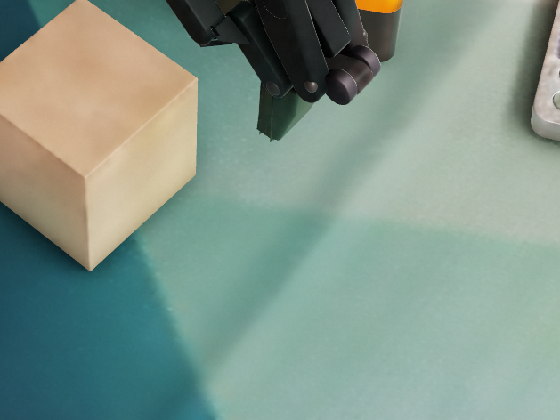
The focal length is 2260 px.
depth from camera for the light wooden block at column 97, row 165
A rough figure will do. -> 80 centimeters.
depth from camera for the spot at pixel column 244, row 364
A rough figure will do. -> 82 centimeters.
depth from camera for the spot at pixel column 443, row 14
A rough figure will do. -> 92 centimeters.
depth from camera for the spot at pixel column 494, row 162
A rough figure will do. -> 88 centimeters.
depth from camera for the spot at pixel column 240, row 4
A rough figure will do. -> 72 centimeters.
